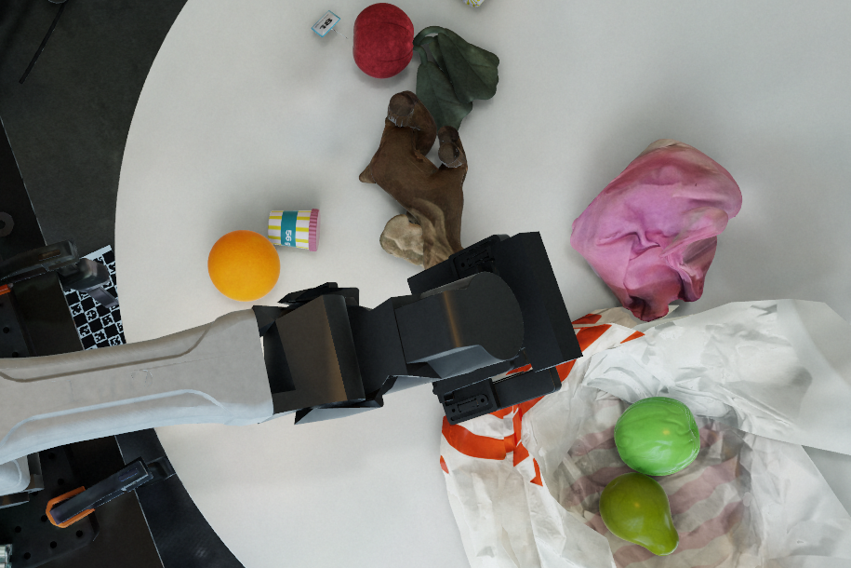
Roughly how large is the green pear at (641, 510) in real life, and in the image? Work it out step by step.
Physical size ≈ 7.6 cm
Edge pixels: (601, 492), (674, 525)
Apparent size = √((674 − 601)² + (525 − 492)²) = 80 px
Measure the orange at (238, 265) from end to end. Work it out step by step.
Physical size ≈ 7.2 cm
Edge pixels: (207, 265), (280, 265)
Apparent size = 280 − 207 = 73 px
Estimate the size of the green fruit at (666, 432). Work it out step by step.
Physical size ≈ 8.0 cm
Edge pixels: (618, 450), (695, 422)
Apparent size = √((695 − 618)² + (450 − 422)²) = 82 px
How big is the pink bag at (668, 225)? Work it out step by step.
Physical size ≈ 16.4 cm
Edge pixels: (608, 286), (725, 169)
Apparent size = √((725 − 608)² + (286 − 169)²) = 165 px
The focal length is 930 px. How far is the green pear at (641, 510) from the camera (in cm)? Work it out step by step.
Distance from the camera = focal length × physical size ÷ apparent size = 930 × 7.6 ÷ 80 = 88.3 cm
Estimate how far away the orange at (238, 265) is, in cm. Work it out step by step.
Distance from the camera = focal length × physical size ÷ apparent size = 930 × 7.2 ÷ 73 = 91.7 cm
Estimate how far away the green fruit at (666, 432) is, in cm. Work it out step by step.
Distance from the camera = focal length × physical size ÷ apparent size = 930 × 8.0 ÷ 82 = 90.7 cm
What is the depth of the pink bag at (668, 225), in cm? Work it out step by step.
Distance from the camera = focal length × physical size ÷ apparent size = 930 × 16.4 ÷ 165 = 92.4 cm
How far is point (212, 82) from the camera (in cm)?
100.0
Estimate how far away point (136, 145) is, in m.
0.981
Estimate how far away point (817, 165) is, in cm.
104.6
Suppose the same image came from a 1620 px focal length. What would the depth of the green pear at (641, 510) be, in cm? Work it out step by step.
Distance from the camera = focal length × physical size ÷ apparent size = 1620 × 7.6 ÷ 80 = 153.9 cm
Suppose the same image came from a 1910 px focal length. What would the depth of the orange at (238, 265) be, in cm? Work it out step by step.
Distance from the camera = focal length × physical size ÷ apparent size = 1910 × 7.2 ÷ 73 = 188.4 cm
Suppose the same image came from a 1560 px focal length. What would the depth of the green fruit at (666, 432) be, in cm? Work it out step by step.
Distance from the camera = focal length × physical size ÷ apparent size = 1560 × 8.0 ÷ 82 = 152.2 cm
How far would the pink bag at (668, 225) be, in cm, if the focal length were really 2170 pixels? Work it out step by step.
Distance from the camera = focal length × physical size ÷ apparent size = 2170 × 16.4 ÷ 165 = 215.7 cm
